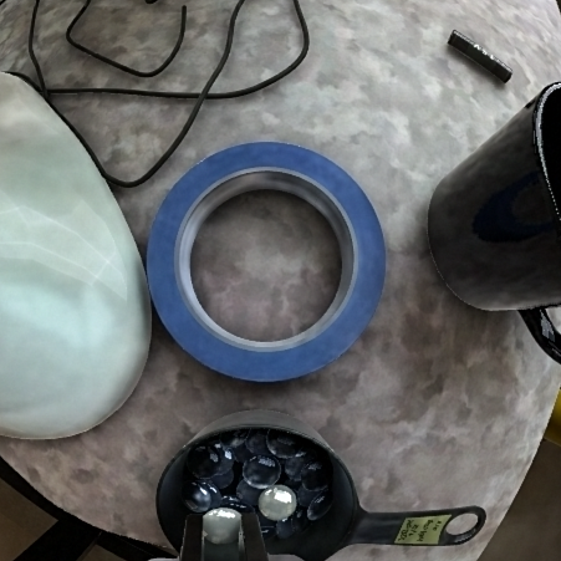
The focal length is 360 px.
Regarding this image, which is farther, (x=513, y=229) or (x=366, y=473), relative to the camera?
(x=366, y=473)

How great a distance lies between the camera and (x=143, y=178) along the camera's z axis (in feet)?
0.569

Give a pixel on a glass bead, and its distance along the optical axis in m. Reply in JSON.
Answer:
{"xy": [214, 530], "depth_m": 0.107}

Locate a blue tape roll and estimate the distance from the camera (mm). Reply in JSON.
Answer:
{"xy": [360, 299], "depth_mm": 151}

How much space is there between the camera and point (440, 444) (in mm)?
172

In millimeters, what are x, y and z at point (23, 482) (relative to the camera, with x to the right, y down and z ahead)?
(-558, 466, 559)

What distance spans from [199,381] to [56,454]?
0.103m

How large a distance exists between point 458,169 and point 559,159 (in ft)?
0.191

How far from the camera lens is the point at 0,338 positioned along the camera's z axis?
0.122 m

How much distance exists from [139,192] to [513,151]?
17.4 cm

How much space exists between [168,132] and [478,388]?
225mm

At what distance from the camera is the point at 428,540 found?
0.133 m

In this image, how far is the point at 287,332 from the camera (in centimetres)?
17.4

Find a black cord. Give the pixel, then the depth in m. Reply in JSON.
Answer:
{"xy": [205, 88], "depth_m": 0.176}

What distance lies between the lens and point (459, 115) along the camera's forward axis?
189mm

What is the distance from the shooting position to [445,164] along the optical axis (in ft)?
0.609

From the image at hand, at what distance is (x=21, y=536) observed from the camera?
0.637 m

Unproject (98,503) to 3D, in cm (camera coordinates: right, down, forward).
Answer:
(-10.0, 13.3, 16.0)

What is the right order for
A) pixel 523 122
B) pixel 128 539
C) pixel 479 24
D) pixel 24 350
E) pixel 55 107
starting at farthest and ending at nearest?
pixel 128 539, pixel 479 24, pixel 55 107, pixel 24 350, pixel 523 122

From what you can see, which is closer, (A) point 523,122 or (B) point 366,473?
(A) point 523,122
